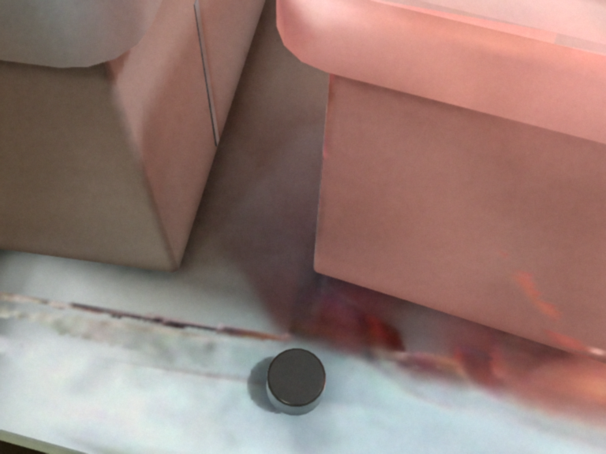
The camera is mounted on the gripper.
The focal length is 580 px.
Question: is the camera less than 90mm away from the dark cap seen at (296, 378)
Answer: No

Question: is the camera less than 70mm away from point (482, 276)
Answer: No

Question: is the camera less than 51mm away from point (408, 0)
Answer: No

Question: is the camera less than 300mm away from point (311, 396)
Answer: Yes

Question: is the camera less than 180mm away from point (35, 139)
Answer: Yes

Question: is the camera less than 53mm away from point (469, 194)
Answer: No

